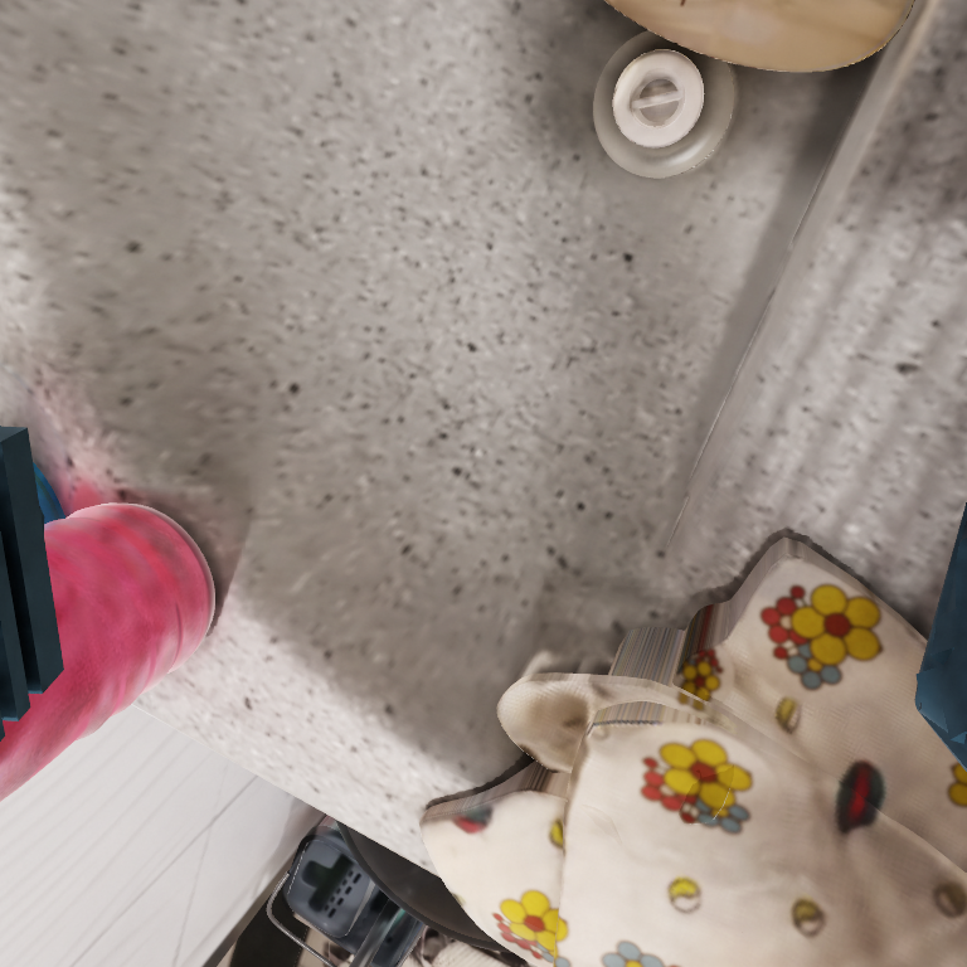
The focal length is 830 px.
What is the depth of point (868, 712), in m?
0.26
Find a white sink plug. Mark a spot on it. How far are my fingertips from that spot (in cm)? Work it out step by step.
Where the fingertips would meet: pixel (486, 577), depth ~ 7.4 cm
White sink plug: pixel (667, 88), depth ~ 33.2 cm
Ahead = object depth - fingertip depth = 33.2 - 7.4 = 25.8 cm
Right of the fingertips ~ 7.4 cm
Down from the fingertips ~ -16.7 cm
Total distance = sqrt(ahead**2 + right**2 + down**2) = sqrt(25.8**2 + 7.4**2 + (-16.7)**2) = 31.6 cm
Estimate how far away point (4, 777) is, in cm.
19.6
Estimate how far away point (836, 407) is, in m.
0.28
